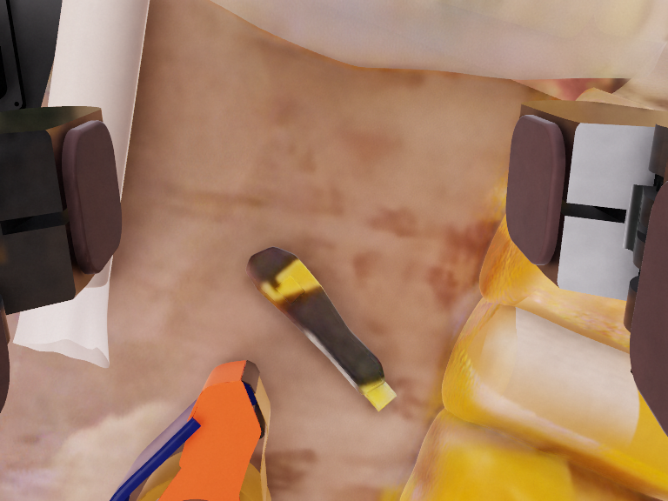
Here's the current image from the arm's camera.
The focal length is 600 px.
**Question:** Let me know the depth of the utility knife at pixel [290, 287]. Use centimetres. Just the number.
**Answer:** 41.0

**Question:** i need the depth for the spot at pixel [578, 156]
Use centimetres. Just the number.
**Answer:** 11.2

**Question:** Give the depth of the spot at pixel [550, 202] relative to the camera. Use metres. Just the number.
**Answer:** 0.118

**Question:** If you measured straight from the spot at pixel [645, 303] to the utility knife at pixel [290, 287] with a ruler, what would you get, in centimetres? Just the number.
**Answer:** 33.8

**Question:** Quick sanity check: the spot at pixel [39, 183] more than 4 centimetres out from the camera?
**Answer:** yes

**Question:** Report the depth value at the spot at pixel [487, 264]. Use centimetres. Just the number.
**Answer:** 40.8

